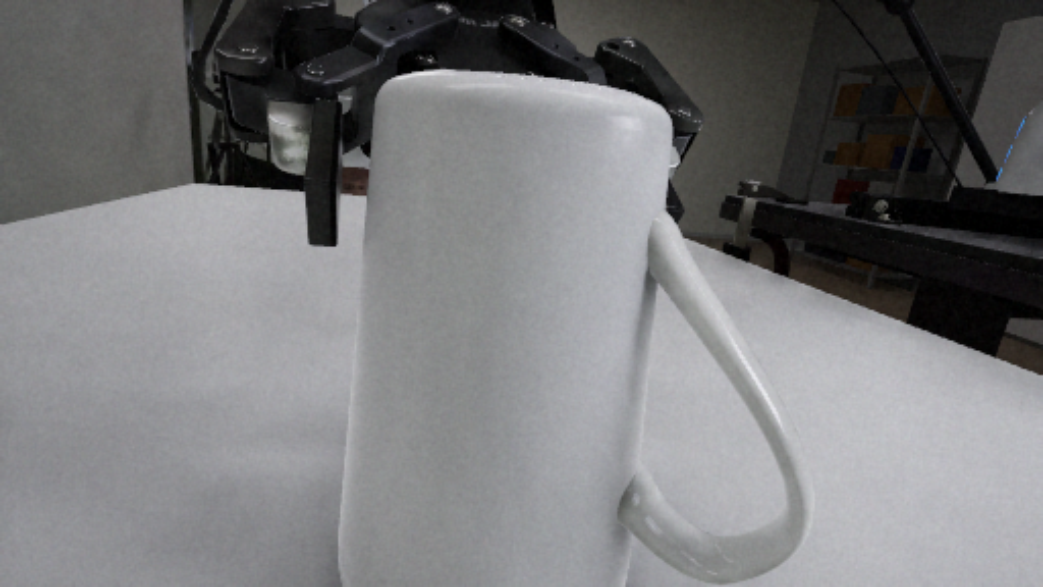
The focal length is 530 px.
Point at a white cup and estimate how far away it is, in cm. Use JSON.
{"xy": [461, 475], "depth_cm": 10.9}
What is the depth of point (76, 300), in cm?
32.2
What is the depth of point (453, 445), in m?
0.11
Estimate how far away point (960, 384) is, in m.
0.33
